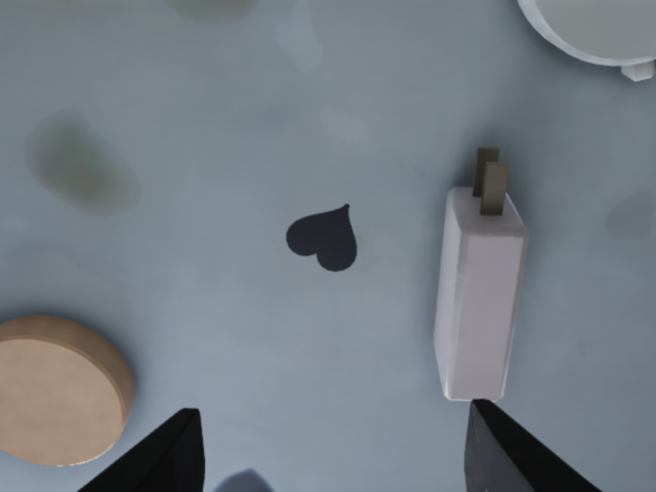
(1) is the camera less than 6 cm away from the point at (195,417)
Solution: no
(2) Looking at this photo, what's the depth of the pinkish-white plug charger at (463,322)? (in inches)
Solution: 7.4 in
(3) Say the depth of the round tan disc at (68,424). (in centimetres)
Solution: 23.3 cm
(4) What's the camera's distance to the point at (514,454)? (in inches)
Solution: 3.3 in
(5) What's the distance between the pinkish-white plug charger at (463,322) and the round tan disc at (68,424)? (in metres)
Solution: 0.142 m
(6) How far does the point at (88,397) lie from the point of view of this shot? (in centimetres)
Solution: 22.8 cm
